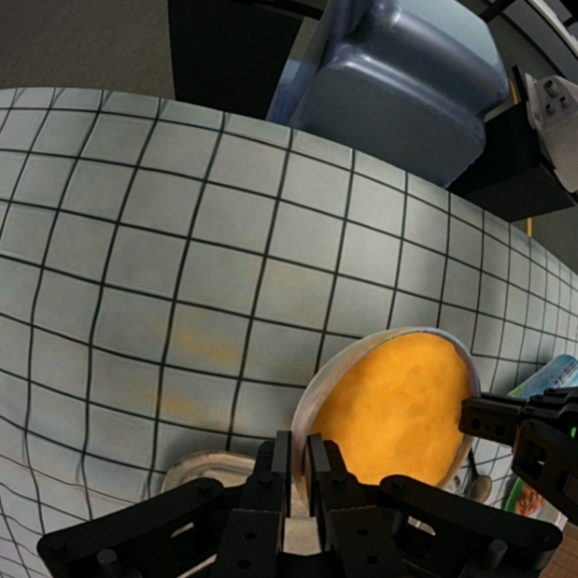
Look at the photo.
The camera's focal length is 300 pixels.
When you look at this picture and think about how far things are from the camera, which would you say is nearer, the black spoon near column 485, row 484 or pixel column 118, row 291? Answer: Pixel column 118, row 291
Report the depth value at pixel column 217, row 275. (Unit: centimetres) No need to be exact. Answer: 17 centimetres
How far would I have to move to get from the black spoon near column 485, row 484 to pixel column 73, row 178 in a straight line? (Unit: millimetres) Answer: 454 millimetres
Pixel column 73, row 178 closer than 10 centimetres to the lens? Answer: No
